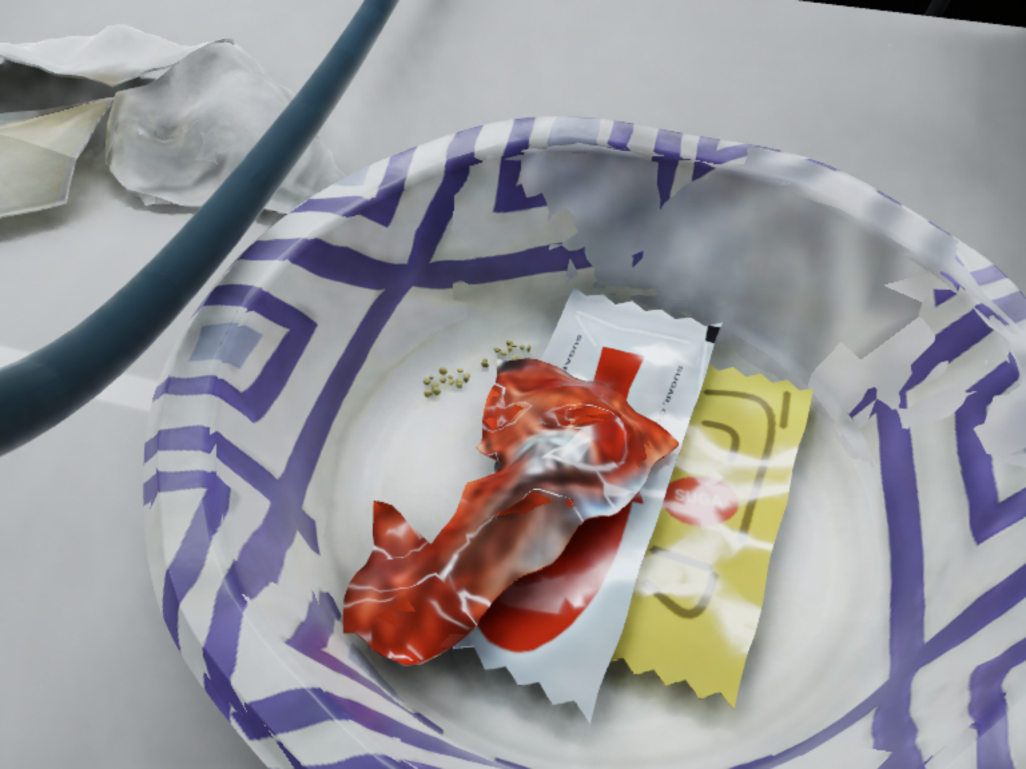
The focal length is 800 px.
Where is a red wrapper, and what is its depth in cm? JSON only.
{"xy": [537, 414], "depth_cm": 15.2}
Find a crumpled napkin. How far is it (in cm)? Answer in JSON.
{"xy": [218, 100], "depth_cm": 21.5}
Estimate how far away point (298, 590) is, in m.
0.12
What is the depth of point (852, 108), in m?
0.24
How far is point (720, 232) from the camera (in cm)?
17.1
